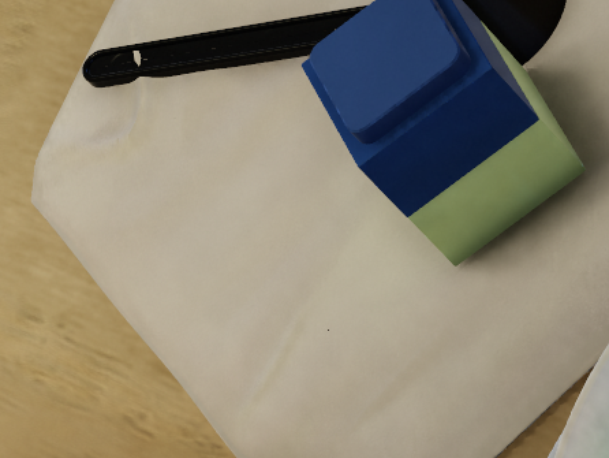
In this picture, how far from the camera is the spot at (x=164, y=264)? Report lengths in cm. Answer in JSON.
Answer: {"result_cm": 114.7}
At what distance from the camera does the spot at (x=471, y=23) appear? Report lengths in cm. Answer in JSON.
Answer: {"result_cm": 109.2}
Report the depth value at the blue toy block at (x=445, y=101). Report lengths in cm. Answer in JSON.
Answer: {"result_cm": 107.6}
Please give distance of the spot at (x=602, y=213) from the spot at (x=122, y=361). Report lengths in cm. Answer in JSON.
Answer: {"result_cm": 11.0}
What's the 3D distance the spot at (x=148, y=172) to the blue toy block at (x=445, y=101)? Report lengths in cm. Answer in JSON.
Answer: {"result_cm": 10.6}
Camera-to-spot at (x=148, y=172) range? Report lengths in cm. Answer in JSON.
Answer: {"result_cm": 116.3}
